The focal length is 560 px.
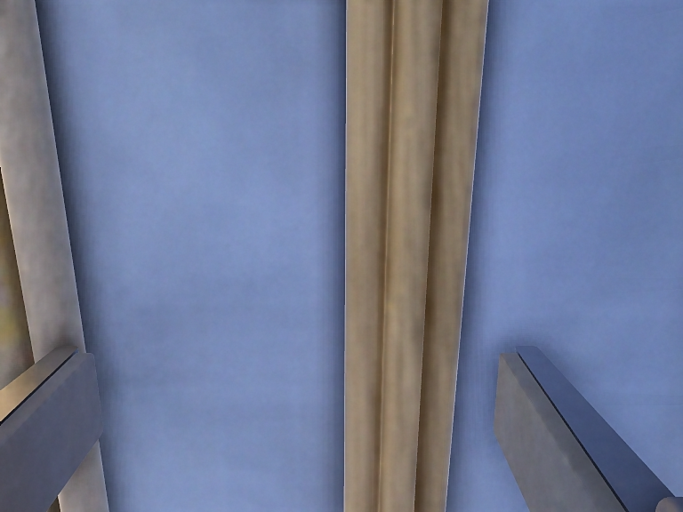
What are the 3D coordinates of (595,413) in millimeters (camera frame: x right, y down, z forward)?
(38, 24, 84)

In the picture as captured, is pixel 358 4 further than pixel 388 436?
No

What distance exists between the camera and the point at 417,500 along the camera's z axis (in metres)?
0.121

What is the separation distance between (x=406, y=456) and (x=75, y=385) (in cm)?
6.5

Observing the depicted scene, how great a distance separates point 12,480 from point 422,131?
0.271 feet

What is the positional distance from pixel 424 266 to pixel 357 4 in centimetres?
4.7

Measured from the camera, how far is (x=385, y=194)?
0.335 feet

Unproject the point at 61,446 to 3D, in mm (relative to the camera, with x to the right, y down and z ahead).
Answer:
(-47, 32, 94)

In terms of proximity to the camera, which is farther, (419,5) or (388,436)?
(388,436)

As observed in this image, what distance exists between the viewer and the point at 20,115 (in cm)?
9.5

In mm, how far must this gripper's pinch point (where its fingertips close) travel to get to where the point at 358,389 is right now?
12

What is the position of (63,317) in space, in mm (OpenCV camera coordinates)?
(-53, 12, 107)

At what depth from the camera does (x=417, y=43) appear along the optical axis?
91 mm

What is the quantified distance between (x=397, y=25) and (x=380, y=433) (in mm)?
80

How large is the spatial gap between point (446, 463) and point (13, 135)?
10.4 centimetres

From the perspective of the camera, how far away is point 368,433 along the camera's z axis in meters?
0.115

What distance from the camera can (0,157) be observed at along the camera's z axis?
98mm

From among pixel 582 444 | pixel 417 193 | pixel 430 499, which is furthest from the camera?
pixel 430 499

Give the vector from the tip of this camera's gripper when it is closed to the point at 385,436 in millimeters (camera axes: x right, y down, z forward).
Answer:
(18, 10, 5)

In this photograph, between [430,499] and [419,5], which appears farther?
[430,499]

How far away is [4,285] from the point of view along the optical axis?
0.105 m

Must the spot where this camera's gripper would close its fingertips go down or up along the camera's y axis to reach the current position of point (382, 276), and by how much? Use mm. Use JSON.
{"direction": "up", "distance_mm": 23}

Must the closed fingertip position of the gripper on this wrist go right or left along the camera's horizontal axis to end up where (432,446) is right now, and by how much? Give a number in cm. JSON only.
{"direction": "right", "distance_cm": 2.7}

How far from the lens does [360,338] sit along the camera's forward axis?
0.356 feet

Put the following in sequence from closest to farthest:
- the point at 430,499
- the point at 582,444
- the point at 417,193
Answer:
the point at 582,444, the point at 417,193, the point at 430,499

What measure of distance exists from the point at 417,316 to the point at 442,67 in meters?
0.045

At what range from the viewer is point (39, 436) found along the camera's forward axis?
87mm
